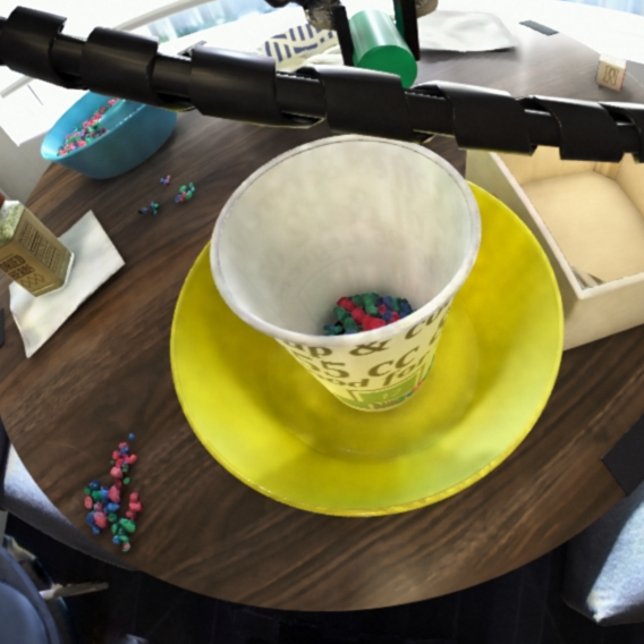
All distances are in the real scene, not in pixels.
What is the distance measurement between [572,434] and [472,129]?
0.20 m

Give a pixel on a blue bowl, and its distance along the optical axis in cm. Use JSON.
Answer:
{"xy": [128, 144], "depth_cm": 34.4}

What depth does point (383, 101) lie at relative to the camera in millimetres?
47

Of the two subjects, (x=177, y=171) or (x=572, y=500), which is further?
(x=177, y=171)

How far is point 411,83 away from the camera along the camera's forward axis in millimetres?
169

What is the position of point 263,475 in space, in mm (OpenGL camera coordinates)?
(-23, -60, -152)

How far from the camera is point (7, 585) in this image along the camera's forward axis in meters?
0.80

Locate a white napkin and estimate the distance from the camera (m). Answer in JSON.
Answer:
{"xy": [99, 261], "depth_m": 0.321}

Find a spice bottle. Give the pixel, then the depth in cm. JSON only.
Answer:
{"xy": [11, 246], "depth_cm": 25.6}

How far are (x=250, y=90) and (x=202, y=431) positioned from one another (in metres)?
0.14

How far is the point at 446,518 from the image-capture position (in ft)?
0.59

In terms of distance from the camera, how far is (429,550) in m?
0.17

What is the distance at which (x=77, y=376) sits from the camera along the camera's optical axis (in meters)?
0.27

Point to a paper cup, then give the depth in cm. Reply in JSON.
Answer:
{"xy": [322, 215], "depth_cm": 17.7}

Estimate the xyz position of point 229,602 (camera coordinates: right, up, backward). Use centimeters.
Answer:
(-29.2, -87.9, -105.9)

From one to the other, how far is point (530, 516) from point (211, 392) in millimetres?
168

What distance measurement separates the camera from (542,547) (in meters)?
0.16

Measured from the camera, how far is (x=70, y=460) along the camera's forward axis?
239 millimetres

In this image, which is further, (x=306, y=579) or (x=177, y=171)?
(x=177, y=171)

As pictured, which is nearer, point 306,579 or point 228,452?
point 228,452
